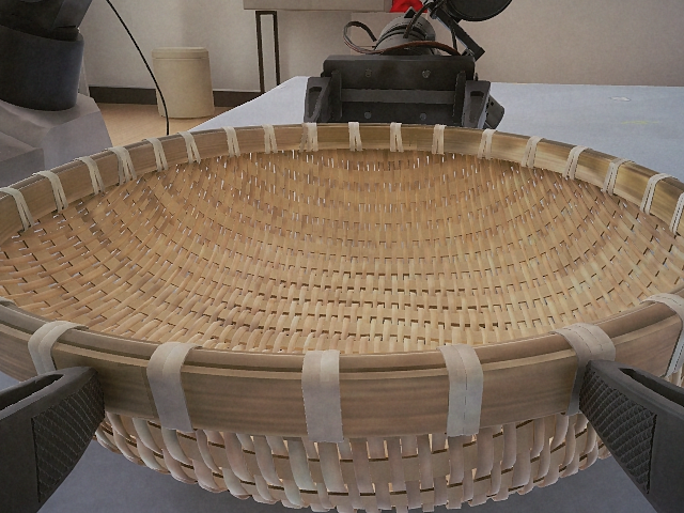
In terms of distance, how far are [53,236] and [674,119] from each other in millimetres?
873

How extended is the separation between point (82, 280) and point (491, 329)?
0.184 m

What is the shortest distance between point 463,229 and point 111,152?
198 millimetres

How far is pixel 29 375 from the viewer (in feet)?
0.381

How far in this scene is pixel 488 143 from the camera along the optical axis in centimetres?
32.2

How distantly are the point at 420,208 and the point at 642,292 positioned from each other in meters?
0.142

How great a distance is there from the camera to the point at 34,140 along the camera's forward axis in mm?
462

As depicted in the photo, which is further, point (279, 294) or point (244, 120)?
point (244, 120)

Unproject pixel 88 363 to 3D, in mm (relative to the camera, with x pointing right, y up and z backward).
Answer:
(-49, -21, -105)

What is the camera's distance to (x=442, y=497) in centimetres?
12.5

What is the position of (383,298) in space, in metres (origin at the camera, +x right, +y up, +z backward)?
(0.021, -0.022, -0.288)

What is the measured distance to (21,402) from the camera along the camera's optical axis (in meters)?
0.084

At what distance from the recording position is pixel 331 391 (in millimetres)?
98

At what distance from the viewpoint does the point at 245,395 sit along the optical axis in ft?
0.330

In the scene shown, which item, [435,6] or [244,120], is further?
[244,120]

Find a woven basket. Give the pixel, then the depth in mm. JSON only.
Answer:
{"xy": [379, 393], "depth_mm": 100}

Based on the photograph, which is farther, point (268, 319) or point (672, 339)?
point (268, 319)

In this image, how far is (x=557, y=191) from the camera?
302mm
